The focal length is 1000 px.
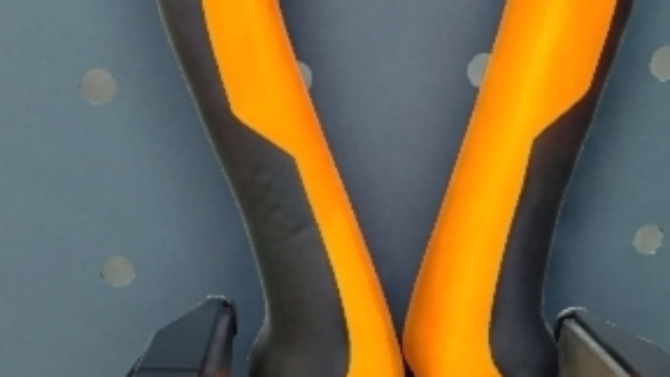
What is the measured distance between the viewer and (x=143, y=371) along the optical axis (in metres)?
0.095

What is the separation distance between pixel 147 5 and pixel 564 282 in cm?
6.9

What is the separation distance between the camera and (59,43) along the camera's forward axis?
12.6 centimetres

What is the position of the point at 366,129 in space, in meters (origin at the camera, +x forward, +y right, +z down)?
(0.134, 0.004, -0.008)

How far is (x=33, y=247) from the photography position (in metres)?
0.133

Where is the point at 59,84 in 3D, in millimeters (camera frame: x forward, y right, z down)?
(127, -35, -13)

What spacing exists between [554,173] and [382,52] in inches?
1.11

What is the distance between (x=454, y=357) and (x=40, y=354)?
58mm

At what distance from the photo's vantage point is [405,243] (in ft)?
0.456

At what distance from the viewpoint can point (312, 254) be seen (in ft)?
0.381

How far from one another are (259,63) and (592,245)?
0.195ft

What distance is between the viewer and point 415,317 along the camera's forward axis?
0.129m

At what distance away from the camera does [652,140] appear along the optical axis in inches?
5.49

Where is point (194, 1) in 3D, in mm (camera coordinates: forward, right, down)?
(108, -15, -20)

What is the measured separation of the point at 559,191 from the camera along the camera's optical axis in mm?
120

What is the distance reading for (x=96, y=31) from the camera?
0.126 m
